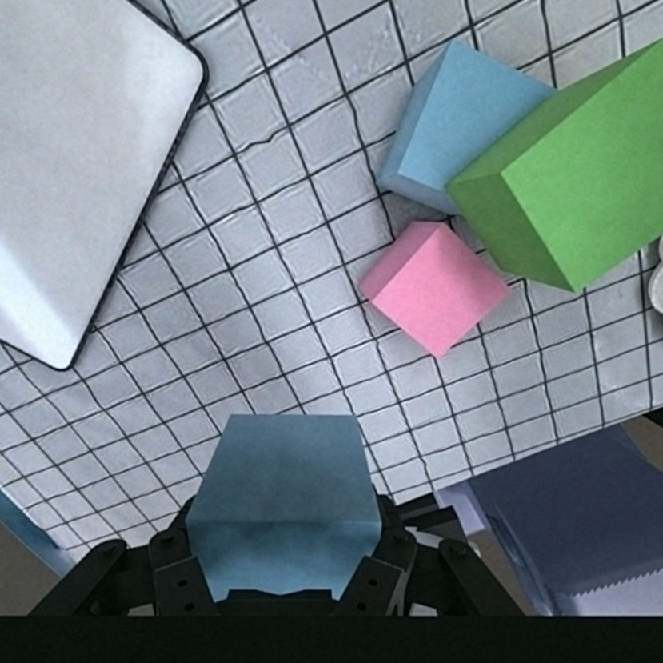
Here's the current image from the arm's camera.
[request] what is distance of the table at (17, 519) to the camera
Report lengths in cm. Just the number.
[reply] 36.4
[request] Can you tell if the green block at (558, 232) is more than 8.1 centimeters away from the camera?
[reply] yes
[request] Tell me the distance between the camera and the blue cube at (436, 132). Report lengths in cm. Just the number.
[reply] 20.8
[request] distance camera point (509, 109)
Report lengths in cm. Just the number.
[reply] 20.8
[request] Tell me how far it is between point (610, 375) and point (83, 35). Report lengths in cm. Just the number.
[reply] 53.0
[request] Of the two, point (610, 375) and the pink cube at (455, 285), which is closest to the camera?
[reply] pink cube at (455, 285)
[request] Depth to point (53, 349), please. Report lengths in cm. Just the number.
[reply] 29.5
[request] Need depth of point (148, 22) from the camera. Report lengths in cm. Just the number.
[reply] 23.0
